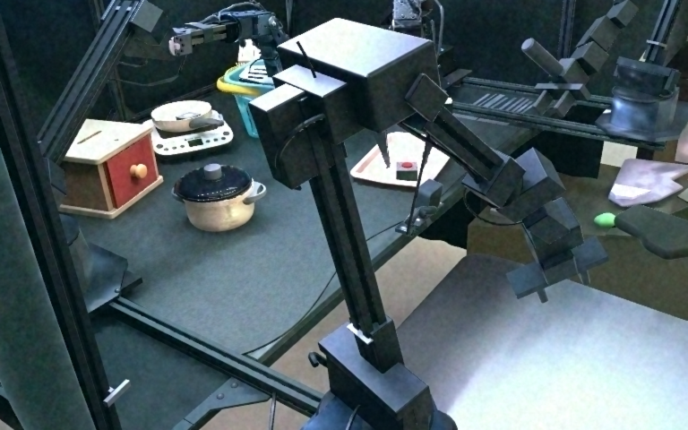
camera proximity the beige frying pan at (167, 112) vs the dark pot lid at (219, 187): the dark pot lid
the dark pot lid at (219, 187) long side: 0.12 m
